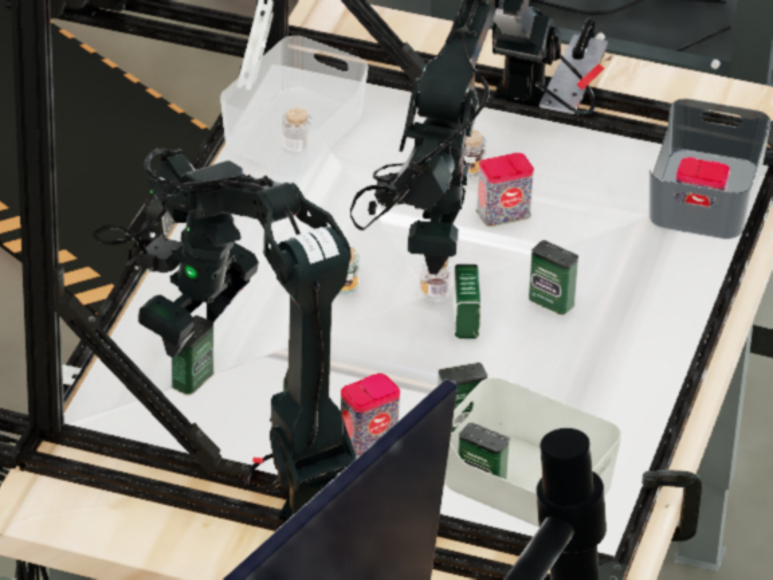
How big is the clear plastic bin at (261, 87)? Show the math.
True size ≈ 21.5 cm
Endpoints: (238, 155), (347, 53)
Size in the image = √((347 − 238)² + (155 − 53)²) = 149 px
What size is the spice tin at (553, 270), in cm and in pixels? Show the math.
True size ≈ 8.9 cm
Endpoints: (550, 311), (555, 244)
Size in the image = √((555 − 550)² + (311 − 244)²) = 67 px
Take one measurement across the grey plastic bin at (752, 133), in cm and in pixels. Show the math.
True size ≈ 14.0 cm
Endpoints: (657, 158), (759, 179)
Size in the image = √((759 − 657)² + (179 − 158)²) = 104 px
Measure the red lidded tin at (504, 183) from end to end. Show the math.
True size ≈ 9.3 cm
Endpoints: (502, 224), (506, 154)
Size in the image = √((506 − 502)² + (224 − 154)²) = 70 px
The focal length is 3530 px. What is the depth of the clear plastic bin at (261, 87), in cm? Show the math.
Distance from the camera = focal length × true size ÷ size in the image = 3530 × 21.5 ÷ 149 = 509.4 cm
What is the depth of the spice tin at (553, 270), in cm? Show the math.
Distance from the camera = focal length × true size ÷ size in the image = 3530 × 8.9 ÷ 67 = 468.9 cm
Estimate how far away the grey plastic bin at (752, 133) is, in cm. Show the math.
Distance from the camera = focal length × true size ÷ size in the image = 3530 × 14.0 ÷ 104 = 475.2 cm
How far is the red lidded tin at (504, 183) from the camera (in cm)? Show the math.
Distance from the camera = focal length × true size ÷ size in the image = 3530 × 9.3 ÷ 70 = 469.0 cm
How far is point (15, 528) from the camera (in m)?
4.216
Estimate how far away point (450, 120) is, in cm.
435.9
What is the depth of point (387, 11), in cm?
507.6
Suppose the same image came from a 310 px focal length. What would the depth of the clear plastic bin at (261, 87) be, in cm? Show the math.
Distance from the camera = focal length × true size ÷ size in the image = 310 × 21.5 ÷ 149 = 44.7 cm
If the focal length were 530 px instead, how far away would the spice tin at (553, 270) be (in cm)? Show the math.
Distance from the camera = focal length × true size ÷ size in the image = 530 × 8.9 ÷ 67 = 70.4 cm
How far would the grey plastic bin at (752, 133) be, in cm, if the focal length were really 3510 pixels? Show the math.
Distance from the camera = focal length × true size ÷ size in the image = 3510 × 14.0 ÷ 104 = 472.5 cm
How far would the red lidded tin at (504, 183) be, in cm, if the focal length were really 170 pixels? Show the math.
Distance from the camera = focal length × true size ÷ size in the image = 170 × 9.3 ÷ 70 = 22.6 cm
